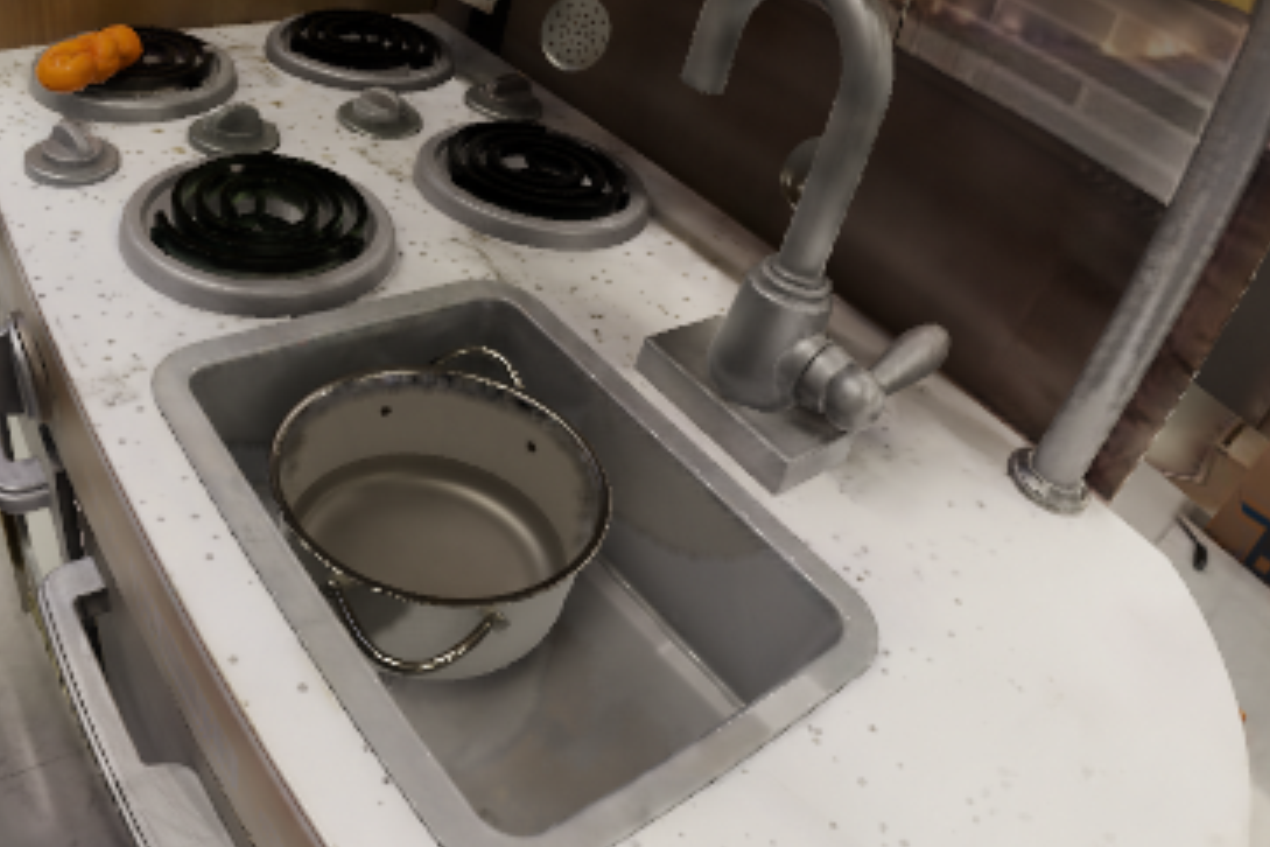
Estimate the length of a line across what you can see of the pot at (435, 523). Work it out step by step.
Real size ~ 13.3 cm
Opposite edges: (357, 371), (538, 642)
Size in pixels = sqrt((538 - 357)**2 + (642 - 371)**2) = 326 px
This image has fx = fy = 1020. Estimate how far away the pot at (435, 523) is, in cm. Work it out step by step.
Distance = focal length * real size / size in pixels = 1020 * 13.3 / 326 = 41.6 cm
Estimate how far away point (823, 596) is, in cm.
35.6
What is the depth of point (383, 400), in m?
0.426
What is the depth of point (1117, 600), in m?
0.384
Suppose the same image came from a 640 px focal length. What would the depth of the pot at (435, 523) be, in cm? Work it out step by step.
Distance = focal length * real size / size in pixels = 640 * 13.3 / 326 = 26.1 cm
